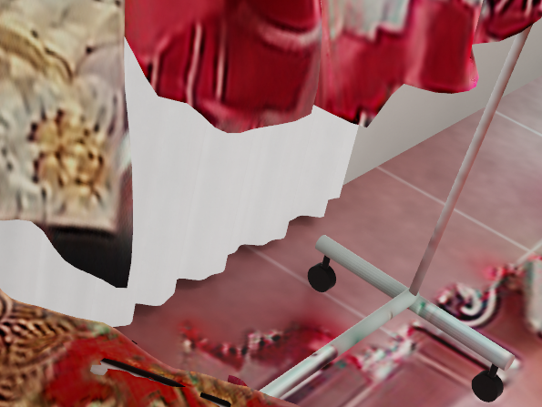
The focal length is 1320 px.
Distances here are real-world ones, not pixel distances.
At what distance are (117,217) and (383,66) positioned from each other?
27.6 cm

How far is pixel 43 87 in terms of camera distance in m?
0.74

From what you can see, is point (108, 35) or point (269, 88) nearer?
point (108, 35)

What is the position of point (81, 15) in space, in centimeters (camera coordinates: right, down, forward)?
(-10.3, -10.2, 71.7)

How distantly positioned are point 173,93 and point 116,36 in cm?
12.1

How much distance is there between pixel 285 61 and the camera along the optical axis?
2.637 ft

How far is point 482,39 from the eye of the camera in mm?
995

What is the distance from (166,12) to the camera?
79.4cm

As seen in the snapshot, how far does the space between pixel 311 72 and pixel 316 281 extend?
57.24 inches

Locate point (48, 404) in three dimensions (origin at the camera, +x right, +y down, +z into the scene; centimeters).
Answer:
(-10.4, 9.4, 61.4)

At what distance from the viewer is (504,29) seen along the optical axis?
99.3cm

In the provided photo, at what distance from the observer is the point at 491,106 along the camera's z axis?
6.191ft

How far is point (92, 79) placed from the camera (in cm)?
73.7

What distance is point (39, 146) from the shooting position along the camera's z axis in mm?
763

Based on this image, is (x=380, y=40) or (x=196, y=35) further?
(x=380, y=40)

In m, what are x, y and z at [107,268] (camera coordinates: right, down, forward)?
(-0.100, 0.039, 0.804)

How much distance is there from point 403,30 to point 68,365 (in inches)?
17.68

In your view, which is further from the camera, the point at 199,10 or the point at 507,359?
the point at 507,359

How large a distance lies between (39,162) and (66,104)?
4.2 cm

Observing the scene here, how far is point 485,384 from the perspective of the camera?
2080mm

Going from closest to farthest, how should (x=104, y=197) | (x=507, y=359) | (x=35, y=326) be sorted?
(x=35, y=326), (x=104, y=197), (x=507, y=359)

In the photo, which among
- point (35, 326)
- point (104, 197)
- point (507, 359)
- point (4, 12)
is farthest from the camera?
point (507, 359)

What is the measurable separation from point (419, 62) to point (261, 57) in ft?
0.71
